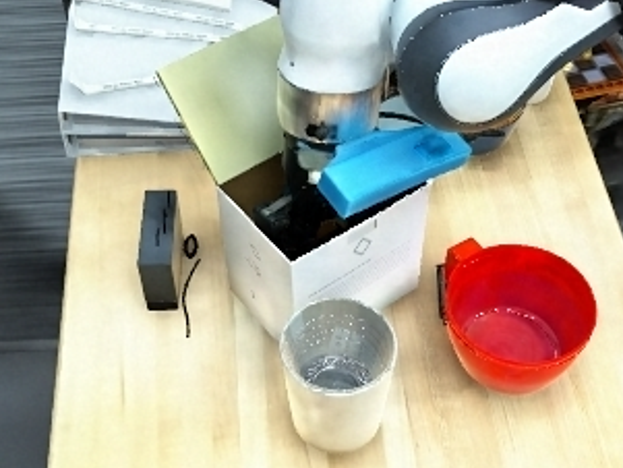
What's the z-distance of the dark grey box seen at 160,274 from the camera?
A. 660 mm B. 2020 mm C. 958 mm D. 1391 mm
C

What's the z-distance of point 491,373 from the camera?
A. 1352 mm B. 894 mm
B

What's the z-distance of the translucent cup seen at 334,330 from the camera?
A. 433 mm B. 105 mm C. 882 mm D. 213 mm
C

